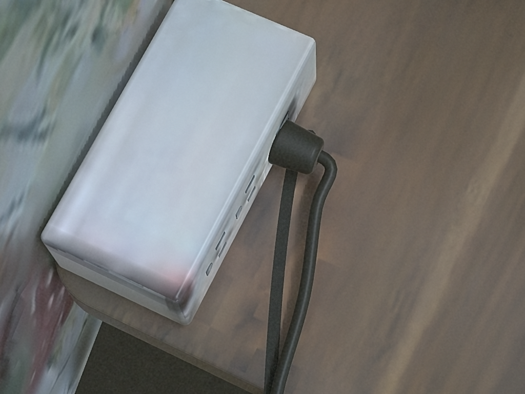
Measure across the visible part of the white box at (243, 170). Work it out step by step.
Real span: about 14.2 cm
Edges: (161, 314), (315, 45)
Span in the image = sqrt((315 - 161)^2 + (314 - 45)^2) = 310 px
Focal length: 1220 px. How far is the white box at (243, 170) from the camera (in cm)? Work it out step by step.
Depth = focal length * real span / span in the image = 1220 * 14.2 / 310 = 55.9 cm
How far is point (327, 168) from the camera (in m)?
0.569
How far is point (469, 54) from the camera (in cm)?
61.0
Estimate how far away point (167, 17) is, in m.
0.570
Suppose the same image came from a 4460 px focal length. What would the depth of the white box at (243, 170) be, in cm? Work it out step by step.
Depth = focal length * real span / span in the image = 4460 * 14.2 / 310 = 204.3 cm
